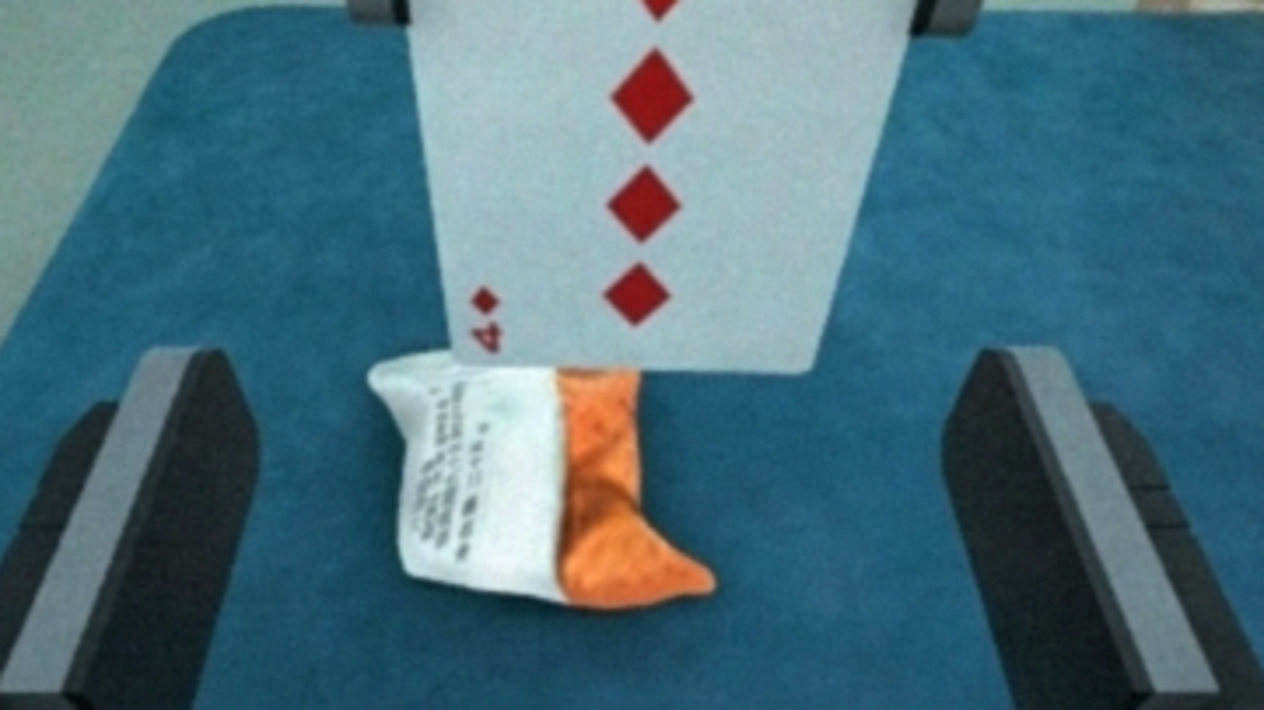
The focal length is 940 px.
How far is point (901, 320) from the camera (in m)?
0.38
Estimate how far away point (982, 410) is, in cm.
10.1
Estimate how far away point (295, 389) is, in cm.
35.5
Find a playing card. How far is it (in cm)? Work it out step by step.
Location: (642, 85)
Opposite edges: (413, 73), (895, 82)
Size in pixels = sqrt((895 - 413)**2 + (82 - 73)**2) = 482 px
Physical size ~ 5.7 cm
Depth = focal length * physical size / size in pixels = 940 * 5.7 / 482 = 11.1 cm
